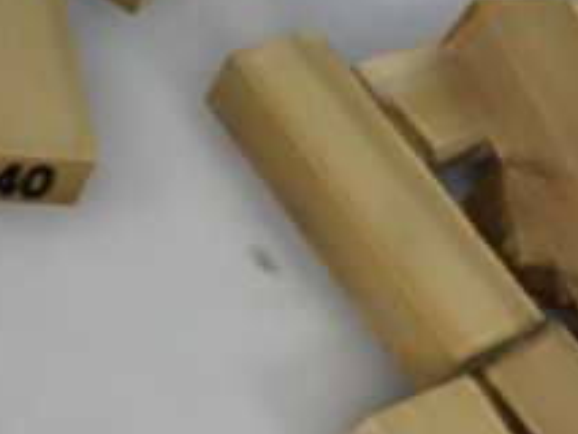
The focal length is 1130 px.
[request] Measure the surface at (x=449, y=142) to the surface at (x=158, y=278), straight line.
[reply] 4.7 cm
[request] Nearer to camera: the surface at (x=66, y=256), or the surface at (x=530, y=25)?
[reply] the surface at (x=66, y=256)
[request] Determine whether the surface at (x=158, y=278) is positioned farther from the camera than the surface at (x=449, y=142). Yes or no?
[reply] no
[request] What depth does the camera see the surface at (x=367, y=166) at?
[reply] 15.3 cm
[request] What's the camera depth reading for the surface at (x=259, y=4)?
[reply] 17.8 cm
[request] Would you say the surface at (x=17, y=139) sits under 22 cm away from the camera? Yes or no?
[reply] yes
